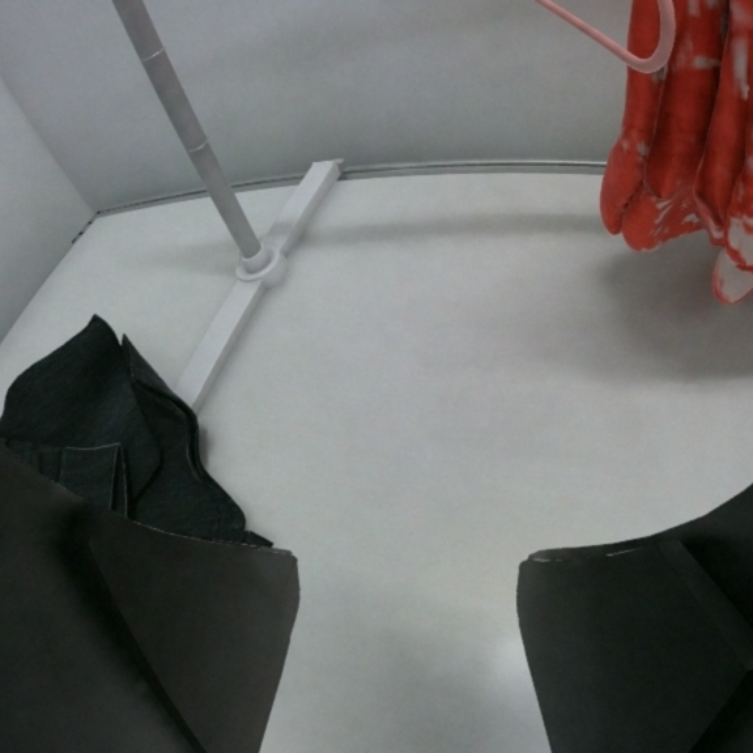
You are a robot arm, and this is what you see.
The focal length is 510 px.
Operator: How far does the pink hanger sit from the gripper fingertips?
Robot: 135mm.
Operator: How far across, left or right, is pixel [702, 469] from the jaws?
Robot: Right 178mm.
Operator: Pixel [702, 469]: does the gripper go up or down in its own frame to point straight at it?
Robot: Down.
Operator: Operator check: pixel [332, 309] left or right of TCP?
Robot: Left.
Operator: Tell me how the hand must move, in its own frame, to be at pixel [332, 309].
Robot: Left 73mm, down 39mm, forward 352mm.
